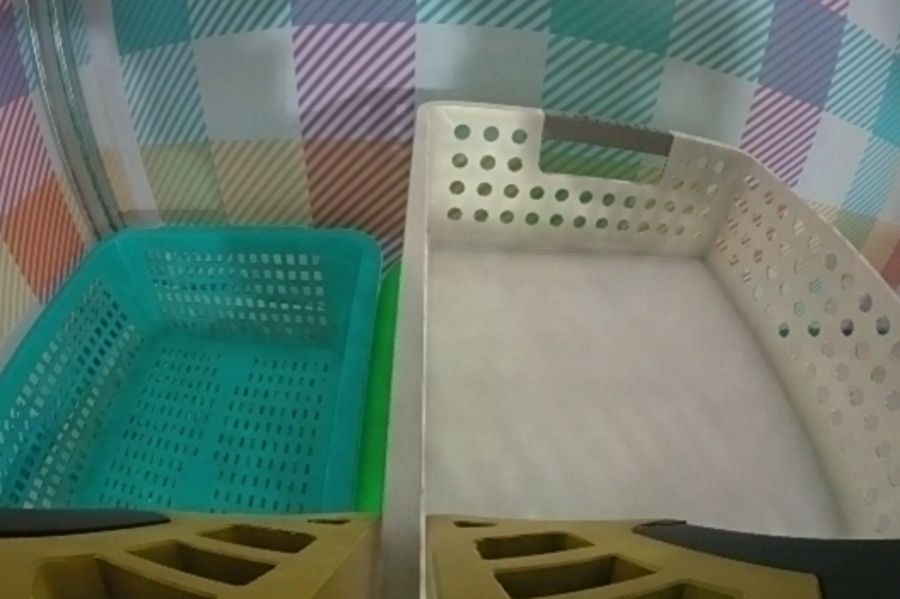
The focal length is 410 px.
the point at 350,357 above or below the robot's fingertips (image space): above
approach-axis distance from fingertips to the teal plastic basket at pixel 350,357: 15 cm
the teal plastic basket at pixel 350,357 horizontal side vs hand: left
